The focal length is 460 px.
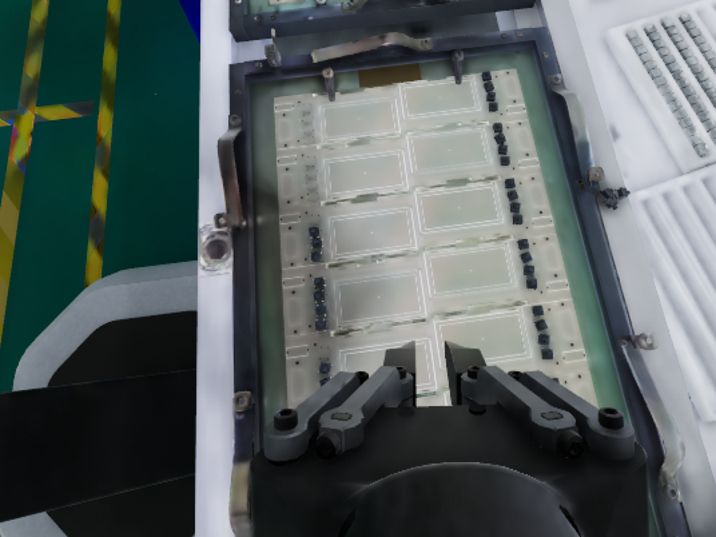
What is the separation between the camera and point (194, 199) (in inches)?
44.56

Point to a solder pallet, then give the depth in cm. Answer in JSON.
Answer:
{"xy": [303, 18], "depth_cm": 33.5}

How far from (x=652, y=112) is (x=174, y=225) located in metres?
1.029

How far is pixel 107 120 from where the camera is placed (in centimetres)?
119.3

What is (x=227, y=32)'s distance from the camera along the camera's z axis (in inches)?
13.70

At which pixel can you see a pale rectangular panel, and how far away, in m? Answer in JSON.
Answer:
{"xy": [488, 211], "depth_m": 0.305}

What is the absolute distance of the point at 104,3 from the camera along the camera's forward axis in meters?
1.260

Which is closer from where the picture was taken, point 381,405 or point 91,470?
point 381,405

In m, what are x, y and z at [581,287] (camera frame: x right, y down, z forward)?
(0.150, 0.009, 0.291)

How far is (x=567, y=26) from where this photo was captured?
1.033 feet

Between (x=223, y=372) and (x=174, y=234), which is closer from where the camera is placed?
(x=223, y=372)

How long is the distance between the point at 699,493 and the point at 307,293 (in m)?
0.257

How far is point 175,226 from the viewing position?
3.695 feet

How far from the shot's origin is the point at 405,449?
0.118 metres

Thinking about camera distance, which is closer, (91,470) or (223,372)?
(223,372)

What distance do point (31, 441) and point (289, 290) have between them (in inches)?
17.65

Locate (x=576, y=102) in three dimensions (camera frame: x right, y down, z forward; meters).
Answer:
(0.151, -0.117, 0.282)

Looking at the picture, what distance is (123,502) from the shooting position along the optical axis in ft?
2.489

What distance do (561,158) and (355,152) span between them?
0.486ft
